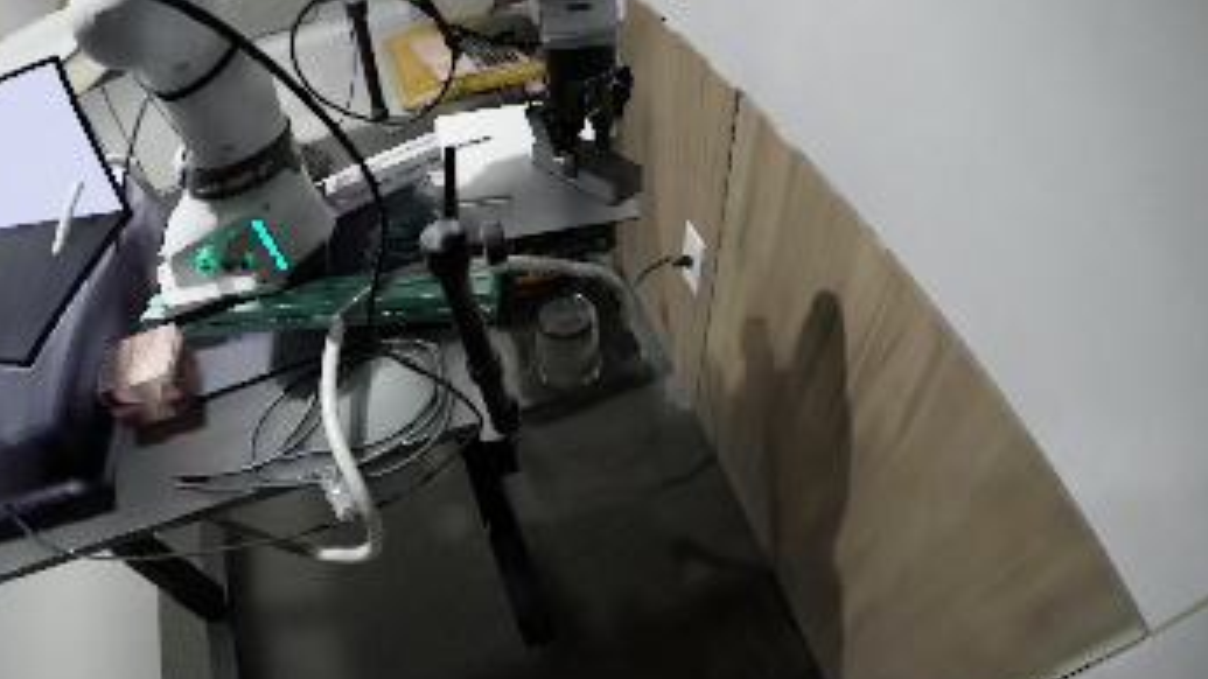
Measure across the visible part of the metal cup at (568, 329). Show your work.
Physical span ≈ 8.6 cm
Opposite edges: (568, 294), (568, 387)
Span in the image = 387 - 294 = 93 px
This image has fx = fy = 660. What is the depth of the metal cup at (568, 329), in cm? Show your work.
Distance = focal length × physical span / span in the image = 660 × 8.6 / 93 = 61.0 cm
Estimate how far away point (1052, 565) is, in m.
0.577
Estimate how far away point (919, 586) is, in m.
0.848
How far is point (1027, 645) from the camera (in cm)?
63.1
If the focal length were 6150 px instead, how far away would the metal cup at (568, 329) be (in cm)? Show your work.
Distance = focal length × physical span / span in the image = 6150 × 8.6 / 93 = 568.7 cm
